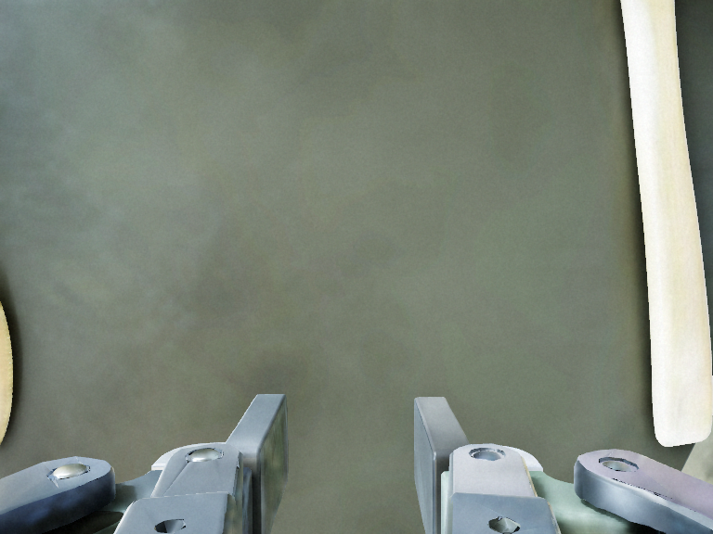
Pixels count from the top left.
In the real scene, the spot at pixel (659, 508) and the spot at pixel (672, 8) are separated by 20.2cm, point to point.
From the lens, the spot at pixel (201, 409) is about 18.7cm away.
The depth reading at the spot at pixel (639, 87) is 20.5cm.
